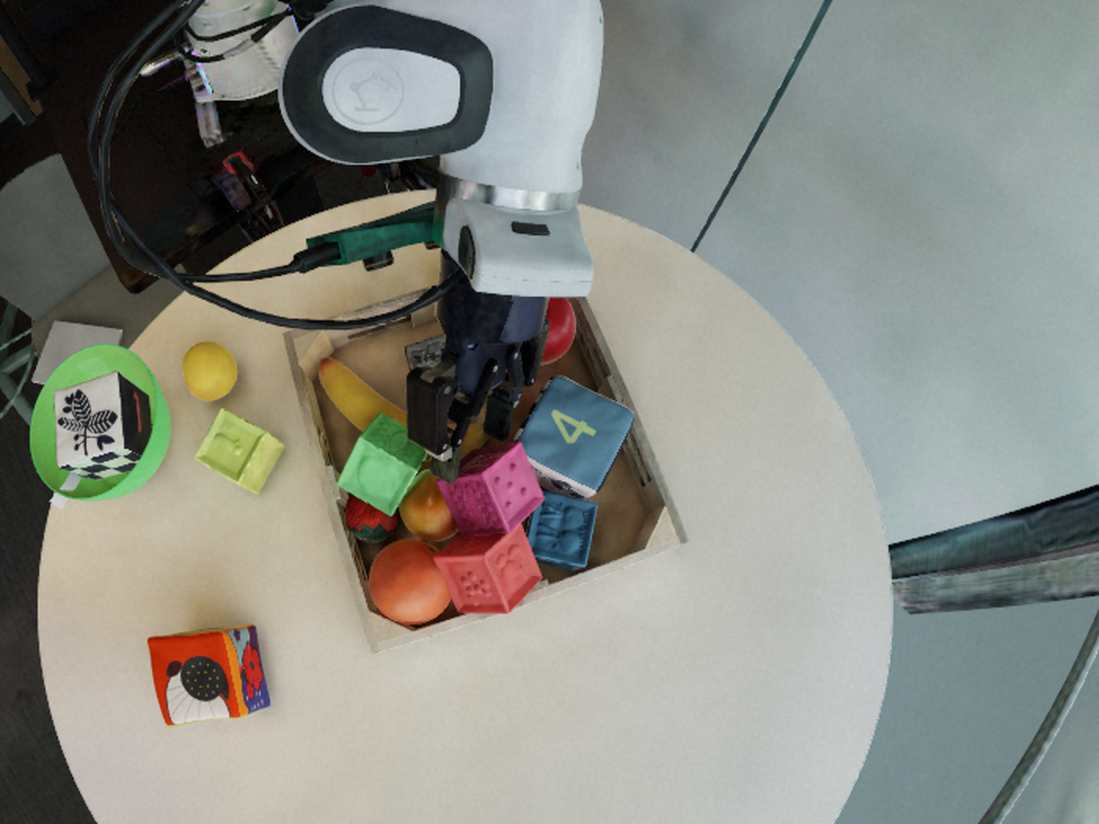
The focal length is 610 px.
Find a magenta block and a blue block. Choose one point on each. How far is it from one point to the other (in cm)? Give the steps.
Magenta block: pixel (495, 498), depth ~ 44.8 cm
Blue block: pixel (562, 416), depth ~ 48.9 cm
Difference in the image plane ~ 8.4 cm
Depth difference = 48.9 - 44.8 = 4.1 cm
Total distance = sqrt(difference in the image plane**2 + depth difference**2) = sqrt(8.4**2 + 4.1**2) = 9.3 cm
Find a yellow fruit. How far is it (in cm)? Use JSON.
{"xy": [212, 374], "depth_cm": 53.5}
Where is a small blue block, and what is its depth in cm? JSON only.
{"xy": [551, 520], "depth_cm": 49.2}
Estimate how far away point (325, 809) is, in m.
0.470
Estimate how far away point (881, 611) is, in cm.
52.1
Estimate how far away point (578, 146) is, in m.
0.317
